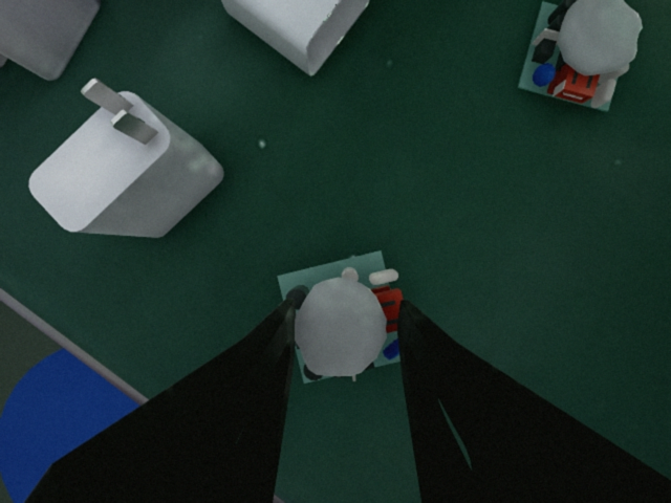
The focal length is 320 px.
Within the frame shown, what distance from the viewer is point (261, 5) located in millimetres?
135

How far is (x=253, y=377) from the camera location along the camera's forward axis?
0.07m

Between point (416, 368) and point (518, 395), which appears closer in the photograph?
point (518, 395)

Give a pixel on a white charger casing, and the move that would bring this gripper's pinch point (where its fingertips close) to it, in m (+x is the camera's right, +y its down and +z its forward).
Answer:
[131, 145], offset (-0.075, -0.059, -0.004)

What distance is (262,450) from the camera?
8.7cm

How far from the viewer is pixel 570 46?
14.0 cm

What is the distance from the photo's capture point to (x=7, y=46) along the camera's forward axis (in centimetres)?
13.8

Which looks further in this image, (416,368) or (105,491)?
(416,368)

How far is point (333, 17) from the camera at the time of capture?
15.9 centimetres

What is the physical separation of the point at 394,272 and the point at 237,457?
0.07 meters

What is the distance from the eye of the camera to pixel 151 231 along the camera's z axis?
0.489 feet

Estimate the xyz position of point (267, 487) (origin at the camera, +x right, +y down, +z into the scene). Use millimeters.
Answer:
(-17, 61, 82)

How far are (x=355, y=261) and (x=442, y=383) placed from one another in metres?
0.07

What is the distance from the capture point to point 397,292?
4.63 inches

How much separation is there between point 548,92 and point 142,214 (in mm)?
195

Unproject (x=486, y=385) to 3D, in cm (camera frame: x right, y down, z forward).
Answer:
(2.8, 2.5, 6.1)

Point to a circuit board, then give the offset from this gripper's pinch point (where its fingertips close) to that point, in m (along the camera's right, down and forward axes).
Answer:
(349, 292), offset (0.001, -0.008, -0.005)

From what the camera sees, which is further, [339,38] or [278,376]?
[339,38]

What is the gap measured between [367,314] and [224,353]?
0.05 meters
